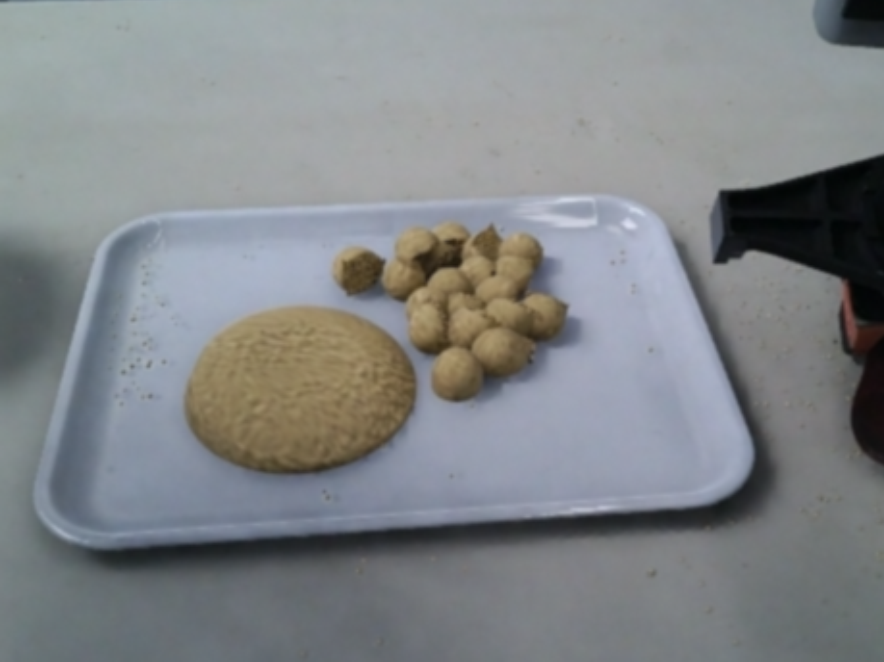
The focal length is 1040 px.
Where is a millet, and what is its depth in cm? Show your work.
Position in the image: (293, 412)
Endpoints: (183, 398), (415, 379)
Apparent size = sqrt((415 - 183)**2 + (398 - 379)**2) = 233 px
True size ~ 9.0 cm
Depth = focal length * true size / apparent size = 1040 * 9.0 / 233 = 40.2 cm
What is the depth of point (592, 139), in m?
0.57
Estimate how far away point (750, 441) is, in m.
0.39
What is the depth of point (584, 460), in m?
0.39
